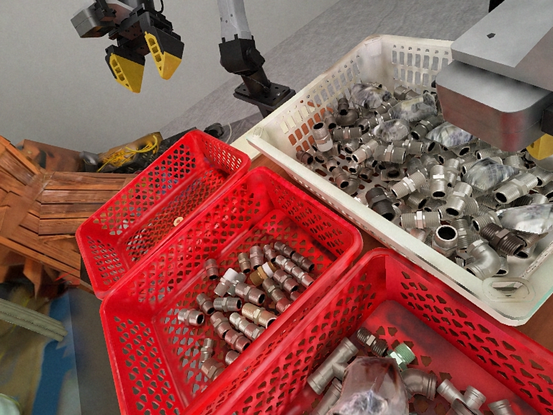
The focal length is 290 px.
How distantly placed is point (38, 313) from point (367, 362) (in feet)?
3.04

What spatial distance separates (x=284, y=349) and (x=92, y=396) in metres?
0.71

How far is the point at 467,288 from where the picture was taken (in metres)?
0.24

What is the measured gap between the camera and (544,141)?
175mm

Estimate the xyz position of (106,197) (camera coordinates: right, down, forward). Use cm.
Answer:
(-60.3, -3.7, 102.8)

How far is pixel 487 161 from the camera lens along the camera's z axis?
0.35m

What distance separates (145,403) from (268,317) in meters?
0.18

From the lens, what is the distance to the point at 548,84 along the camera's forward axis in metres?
0.09

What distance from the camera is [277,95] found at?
2.456 ft

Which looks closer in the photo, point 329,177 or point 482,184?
point 482,184

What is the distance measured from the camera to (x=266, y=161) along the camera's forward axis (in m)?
0.65

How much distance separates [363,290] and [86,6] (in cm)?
53.0

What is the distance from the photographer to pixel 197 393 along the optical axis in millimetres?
395

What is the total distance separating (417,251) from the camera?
0.899 ft

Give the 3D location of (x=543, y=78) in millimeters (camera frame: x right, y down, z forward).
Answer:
(86, -41, 93)

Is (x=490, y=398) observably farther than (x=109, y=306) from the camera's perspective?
No

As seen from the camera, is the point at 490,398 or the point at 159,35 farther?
the point at 159,35
